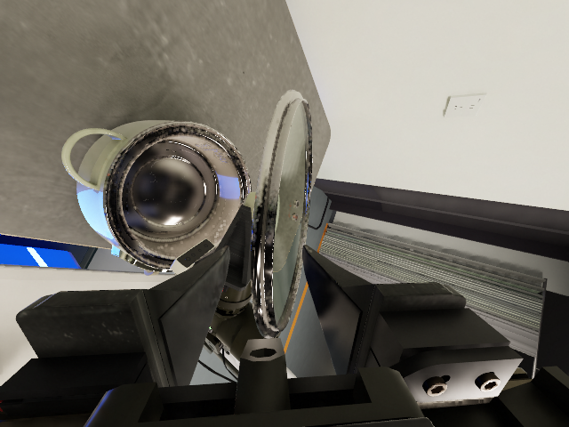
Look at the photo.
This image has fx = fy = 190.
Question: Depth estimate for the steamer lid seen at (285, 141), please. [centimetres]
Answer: ~10.9 cm.

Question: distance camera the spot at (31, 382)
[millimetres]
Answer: ~46 mm.

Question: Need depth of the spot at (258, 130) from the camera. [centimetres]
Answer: ~56.2 cm.

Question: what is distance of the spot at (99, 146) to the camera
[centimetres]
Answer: ~24.9 cm.

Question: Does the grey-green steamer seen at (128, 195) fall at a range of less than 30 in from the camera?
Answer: Yes.

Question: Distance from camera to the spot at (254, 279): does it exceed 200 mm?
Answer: No.

